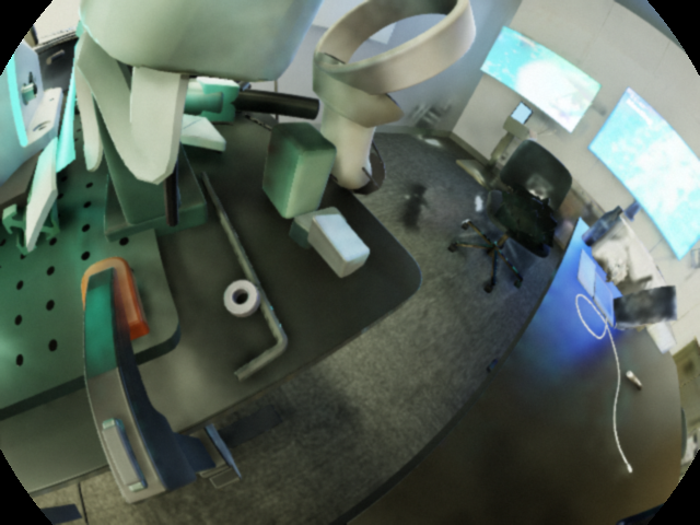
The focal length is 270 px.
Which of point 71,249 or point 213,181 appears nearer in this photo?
point 71,249

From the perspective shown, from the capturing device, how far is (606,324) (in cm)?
54.5

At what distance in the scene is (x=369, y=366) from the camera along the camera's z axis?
1062 mm

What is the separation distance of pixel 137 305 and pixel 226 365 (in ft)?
0.163

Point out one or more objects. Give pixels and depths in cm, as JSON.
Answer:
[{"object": "white curved equipment", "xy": [353, 86], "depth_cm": 11.1}, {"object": "washer", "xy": [234, 291], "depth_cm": 12.9}, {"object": "hex key", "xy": [278, 331], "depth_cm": 12.6}]

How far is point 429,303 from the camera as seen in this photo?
1.382 metres

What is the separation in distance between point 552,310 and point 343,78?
2.054 feet

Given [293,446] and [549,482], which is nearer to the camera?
[549,482]

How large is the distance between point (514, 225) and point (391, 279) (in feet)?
4.569

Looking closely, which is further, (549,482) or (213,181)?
(549,482)

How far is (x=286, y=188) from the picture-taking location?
15.8cm

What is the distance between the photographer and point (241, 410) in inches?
31.51

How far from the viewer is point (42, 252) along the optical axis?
8.6cm

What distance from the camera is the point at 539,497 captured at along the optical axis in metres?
0.219

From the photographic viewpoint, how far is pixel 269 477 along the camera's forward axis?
68.1 centimetres

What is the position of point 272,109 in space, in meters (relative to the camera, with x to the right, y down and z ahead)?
(-0.081, -0.161, 0.250)

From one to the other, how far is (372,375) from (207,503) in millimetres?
805

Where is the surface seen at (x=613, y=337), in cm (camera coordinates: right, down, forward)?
(79.4, 22.6, 52.9)
